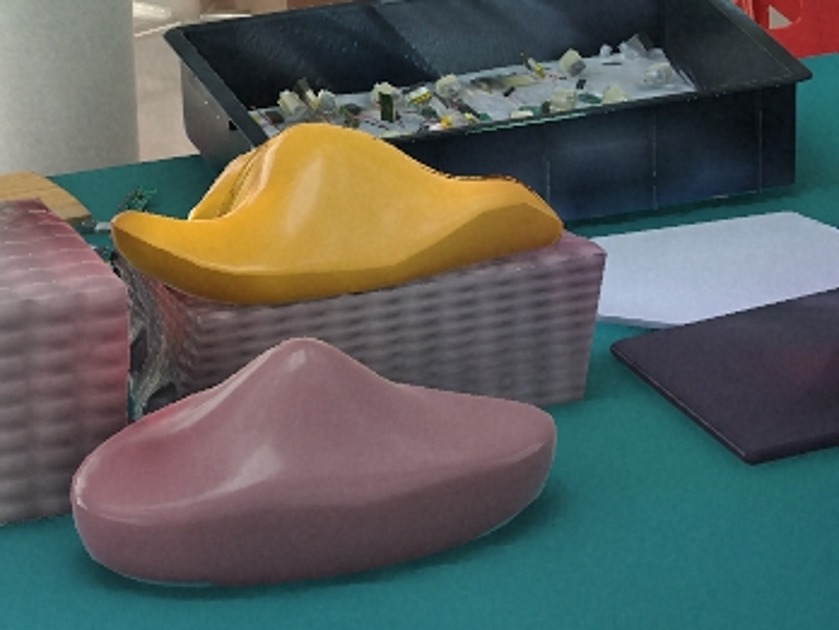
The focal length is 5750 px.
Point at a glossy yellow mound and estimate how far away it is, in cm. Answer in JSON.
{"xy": [399, 218], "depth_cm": 445.9}
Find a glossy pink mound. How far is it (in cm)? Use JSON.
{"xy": [358, 481], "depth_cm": 423.4}
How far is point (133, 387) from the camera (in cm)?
455.6
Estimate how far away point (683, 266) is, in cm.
475.3
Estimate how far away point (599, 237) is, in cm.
482.0
